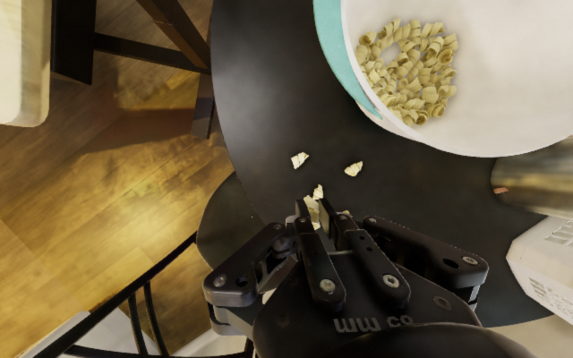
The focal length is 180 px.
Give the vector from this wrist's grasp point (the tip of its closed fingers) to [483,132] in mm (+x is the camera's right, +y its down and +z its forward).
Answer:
(228, -87, 54)

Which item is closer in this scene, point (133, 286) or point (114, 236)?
point (133, 286)

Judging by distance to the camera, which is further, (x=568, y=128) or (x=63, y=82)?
(x=63, y=82)

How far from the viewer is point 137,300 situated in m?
1.177

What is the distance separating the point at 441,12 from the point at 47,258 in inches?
83.28

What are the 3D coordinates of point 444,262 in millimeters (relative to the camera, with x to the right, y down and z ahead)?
(76, 40, 84)

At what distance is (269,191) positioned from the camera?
0.335m

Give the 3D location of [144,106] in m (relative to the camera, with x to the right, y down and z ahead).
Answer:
(-0.833, -0.423, 1.035)

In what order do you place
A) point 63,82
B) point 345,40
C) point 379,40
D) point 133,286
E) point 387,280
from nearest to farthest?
point 387,280 → point 345,40 → point 379,40 → point 133,286 → point 63,82

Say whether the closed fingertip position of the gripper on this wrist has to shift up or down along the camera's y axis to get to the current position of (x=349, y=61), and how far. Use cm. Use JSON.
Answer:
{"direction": "up", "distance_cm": 13.5}

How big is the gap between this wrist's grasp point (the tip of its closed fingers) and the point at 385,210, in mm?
244

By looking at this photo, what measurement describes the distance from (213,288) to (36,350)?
154.9cm

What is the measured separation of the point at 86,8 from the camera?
68.5 cm

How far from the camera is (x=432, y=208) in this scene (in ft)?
1.132

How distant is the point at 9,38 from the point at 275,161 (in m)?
0.325

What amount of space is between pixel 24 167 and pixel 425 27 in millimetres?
1970

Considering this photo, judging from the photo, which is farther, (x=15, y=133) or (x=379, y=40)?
(x=15, y=133)

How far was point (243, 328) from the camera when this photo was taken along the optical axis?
0.072m

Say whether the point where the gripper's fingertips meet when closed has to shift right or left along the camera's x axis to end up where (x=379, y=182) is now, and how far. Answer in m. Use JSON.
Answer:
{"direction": "right", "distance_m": 0.154}

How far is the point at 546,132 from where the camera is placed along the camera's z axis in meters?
0.184

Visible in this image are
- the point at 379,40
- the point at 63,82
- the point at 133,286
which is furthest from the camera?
the point at 63,82

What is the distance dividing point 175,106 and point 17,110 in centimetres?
98.4

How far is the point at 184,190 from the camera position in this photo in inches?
43.19

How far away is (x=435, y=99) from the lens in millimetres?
281

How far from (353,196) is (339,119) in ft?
0.481

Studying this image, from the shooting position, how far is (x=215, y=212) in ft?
2.039

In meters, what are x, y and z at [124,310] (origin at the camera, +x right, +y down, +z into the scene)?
(-1.090, 0.880, 1.184)
